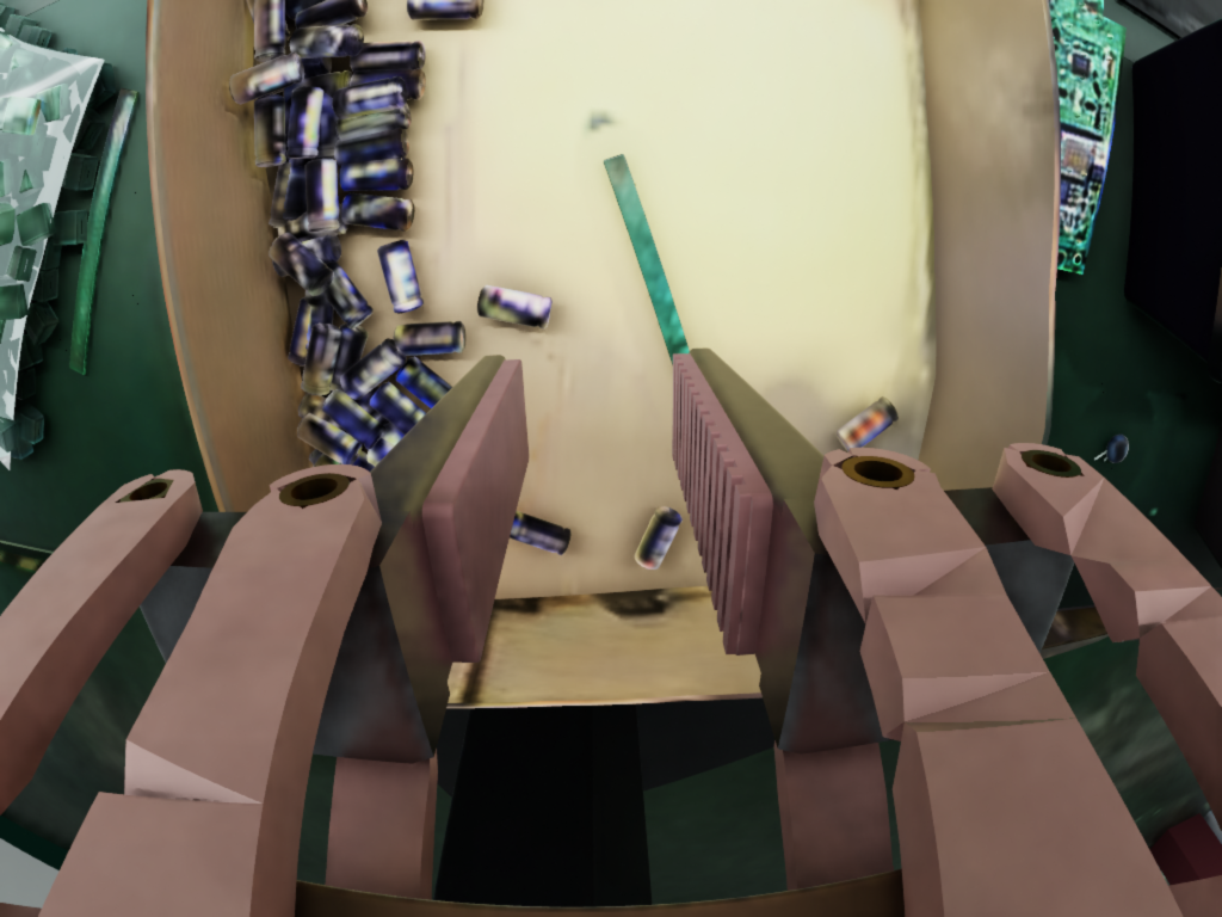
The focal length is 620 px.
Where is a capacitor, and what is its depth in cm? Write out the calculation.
Pixel: (512, 303)
Endpoints: (478, 300), (550, 313)
Size in pixels = sqrt((550 - 478)^2 + (313 - 300)^2) = 73 px
Physical size ≈ 1.8 cm
Distance = focal length * physical size / size in pixels = 620 * 1.8 / 73 = 15.3 cm
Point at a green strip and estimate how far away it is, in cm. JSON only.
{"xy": [78, 342], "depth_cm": 15.5}
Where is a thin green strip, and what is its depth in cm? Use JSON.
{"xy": [642, 253], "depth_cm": 15.1}
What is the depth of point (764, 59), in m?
0.133
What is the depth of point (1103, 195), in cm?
14.6
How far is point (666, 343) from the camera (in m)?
0.161
